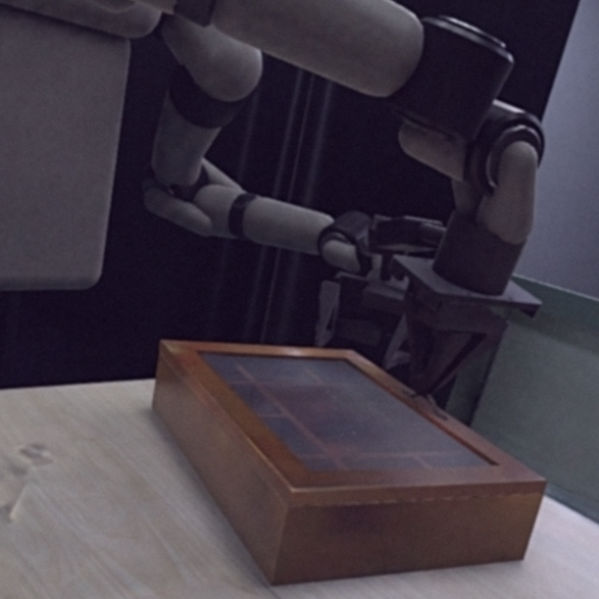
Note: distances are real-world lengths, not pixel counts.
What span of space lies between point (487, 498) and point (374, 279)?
395mm

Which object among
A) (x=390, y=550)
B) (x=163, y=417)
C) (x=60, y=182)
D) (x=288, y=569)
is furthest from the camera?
(x=60, y=182)

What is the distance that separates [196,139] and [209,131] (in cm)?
2.2

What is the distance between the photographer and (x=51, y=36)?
0.723 meters

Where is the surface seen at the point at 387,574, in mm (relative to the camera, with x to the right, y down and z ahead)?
(54, 169, 450)

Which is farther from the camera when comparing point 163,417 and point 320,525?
point 163,417

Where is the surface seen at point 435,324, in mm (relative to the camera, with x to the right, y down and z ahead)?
(96, 18, 524)

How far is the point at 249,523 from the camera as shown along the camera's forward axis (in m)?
0.443

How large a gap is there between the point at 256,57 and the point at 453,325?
44.1 cm

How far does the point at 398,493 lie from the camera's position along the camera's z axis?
0.435m

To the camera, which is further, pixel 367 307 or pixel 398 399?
pixel 367 307

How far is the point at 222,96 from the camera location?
83.6 cm

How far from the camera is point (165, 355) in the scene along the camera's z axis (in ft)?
1.990

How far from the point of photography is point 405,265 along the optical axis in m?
0.549

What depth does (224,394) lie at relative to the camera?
52.5 cm

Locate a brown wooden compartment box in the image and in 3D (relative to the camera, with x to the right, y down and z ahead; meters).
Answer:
[271, 444], at (-0.018, 0.090, 0.456)

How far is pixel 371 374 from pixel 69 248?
371 millimetres

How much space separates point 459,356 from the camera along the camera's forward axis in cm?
56.9
